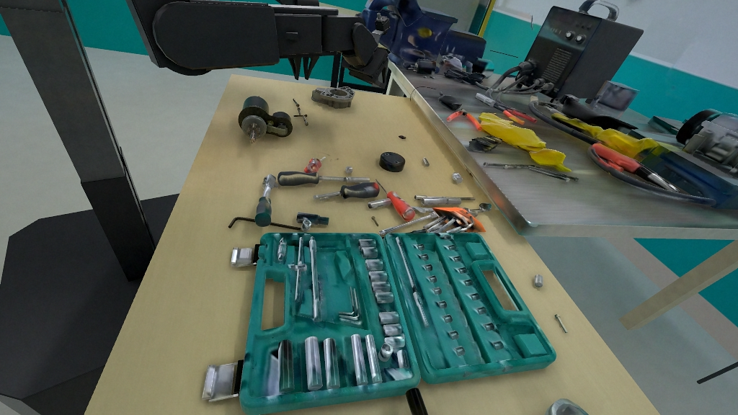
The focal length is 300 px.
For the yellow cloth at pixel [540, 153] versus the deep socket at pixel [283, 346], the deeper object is the yellow cloth.
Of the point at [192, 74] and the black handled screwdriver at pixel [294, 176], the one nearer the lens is the point at [192, 74].
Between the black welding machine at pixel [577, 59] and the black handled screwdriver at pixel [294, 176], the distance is 126 centimetres.
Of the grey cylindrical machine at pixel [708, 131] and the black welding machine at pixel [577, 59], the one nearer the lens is the grey cylindrical machine.
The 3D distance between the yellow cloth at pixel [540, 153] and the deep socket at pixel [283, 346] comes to 77 centimetres.
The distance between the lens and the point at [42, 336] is 72 centimetres.
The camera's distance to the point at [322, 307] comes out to 39 centimetres.
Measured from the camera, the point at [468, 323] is 42 centimetres away.
